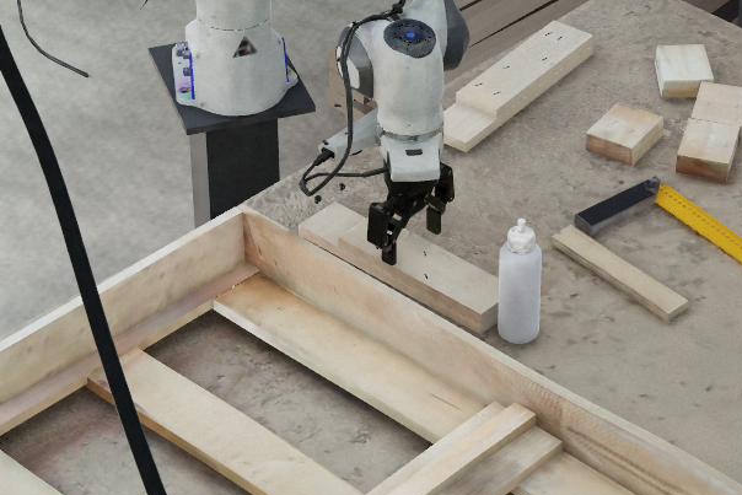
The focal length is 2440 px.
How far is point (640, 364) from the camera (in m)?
3.22
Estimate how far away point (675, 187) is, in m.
3.55
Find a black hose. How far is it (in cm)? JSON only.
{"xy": [23, 107], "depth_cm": 267.2}
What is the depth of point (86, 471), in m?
3.03
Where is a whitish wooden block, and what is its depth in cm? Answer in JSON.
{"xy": [692, 63], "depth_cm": 375.2}
